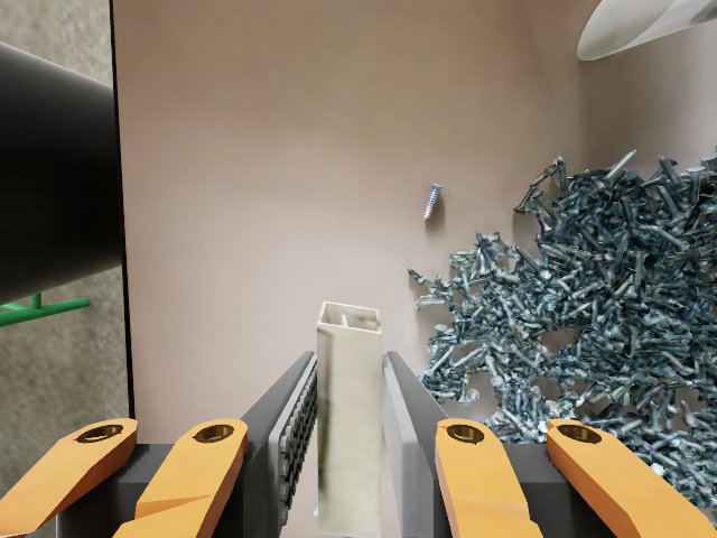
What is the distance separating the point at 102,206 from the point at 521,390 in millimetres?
281

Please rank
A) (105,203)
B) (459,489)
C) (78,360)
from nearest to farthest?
1. (459,489)
2. (105,203)
3. (78,360)

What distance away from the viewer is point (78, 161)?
169 mm

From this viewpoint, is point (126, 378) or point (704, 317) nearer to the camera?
point (704, 317)

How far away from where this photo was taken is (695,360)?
18.2 cm

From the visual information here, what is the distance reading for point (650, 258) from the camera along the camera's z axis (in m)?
0.17

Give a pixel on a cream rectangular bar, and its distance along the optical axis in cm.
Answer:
[346,420], 11.0 cm

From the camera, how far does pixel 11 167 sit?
0.447ft

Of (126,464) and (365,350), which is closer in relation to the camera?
(126,464)

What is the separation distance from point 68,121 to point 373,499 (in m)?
0.25

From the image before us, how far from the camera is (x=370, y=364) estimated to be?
4.04 inches

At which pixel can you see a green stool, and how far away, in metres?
(53, 309), 0.936 metres

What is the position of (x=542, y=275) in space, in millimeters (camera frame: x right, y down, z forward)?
(99, 3, 164)

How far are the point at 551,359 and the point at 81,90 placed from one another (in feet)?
1.08

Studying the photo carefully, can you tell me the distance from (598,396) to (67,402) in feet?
5.46

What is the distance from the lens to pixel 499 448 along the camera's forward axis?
0.05 m

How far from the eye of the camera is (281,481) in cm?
6.2

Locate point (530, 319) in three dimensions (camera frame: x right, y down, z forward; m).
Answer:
(0.098, 0.029, 0.174)

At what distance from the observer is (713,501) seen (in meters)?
0.20
